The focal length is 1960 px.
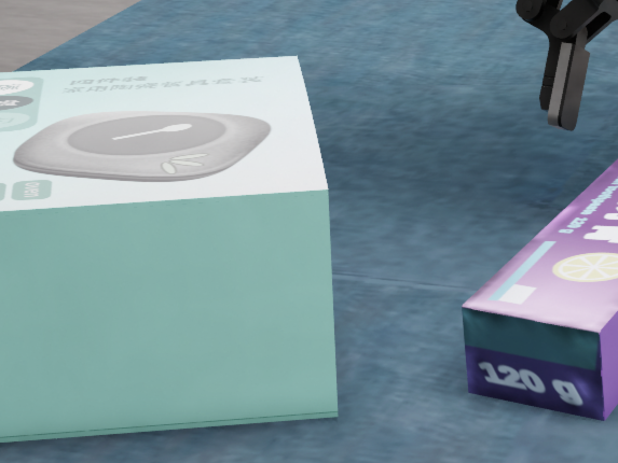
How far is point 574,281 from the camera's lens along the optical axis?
0.78m

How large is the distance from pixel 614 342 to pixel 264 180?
0.487 ft

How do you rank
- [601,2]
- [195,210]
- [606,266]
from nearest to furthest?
[195,210], [606,266], [601,2]

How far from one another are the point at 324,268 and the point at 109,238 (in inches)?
3.19

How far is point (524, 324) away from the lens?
0.75 meters

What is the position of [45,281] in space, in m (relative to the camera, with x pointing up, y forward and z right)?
(-0.019, 0.727, -0.097)

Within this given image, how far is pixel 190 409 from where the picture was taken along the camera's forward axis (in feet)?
2.47

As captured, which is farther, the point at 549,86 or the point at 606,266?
the point at 549,86

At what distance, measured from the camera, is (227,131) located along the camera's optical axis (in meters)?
0.78

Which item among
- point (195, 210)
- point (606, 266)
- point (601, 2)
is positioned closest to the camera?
point (195, 210)

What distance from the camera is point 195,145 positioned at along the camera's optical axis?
0.77m

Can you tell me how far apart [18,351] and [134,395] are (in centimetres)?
4.7

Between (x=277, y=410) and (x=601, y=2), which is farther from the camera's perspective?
(x=601, y=2)

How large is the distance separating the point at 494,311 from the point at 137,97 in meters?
0.18

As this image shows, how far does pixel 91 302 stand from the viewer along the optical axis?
0.73 m

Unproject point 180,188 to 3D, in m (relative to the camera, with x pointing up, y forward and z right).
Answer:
(0.016, 0.728, -0.048)

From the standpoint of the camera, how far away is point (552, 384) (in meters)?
0.75

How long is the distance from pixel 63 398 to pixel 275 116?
0.14 metres

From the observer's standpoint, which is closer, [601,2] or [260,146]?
[260,146]

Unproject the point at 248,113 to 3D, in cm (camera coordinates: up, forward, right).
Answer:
(4.8, 79.7, -2.5)

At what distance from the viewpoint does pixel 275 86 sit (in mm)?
828

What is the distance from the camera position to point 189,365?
74.5 centimetres

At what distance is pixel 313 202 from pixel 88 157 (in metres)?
0.10
